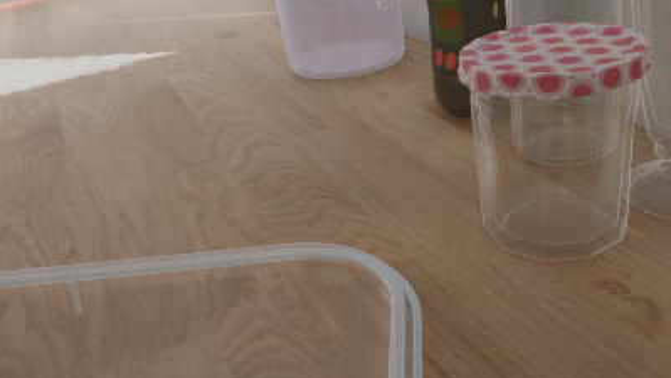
Operator: Relative to the camera, is the glass jar seen at (535, 180) nearer than the point at (461, 2)? True or false?
Robot: true
Operator: Distance from the glass jar seen at (535, 180) to the point at (643, 51), in cm?
Robot: 7.1
Operator: Depth estimate for the point at (468, 93), please. Measure in cm.
Robot: 48.7
Operator: How far into the scene is the point at (643, 51), counting from the camera, in cm?
Robot: 28.4
Operator: From the camera, how far is the point at (468, 52), in cm?
Robot: 31.9
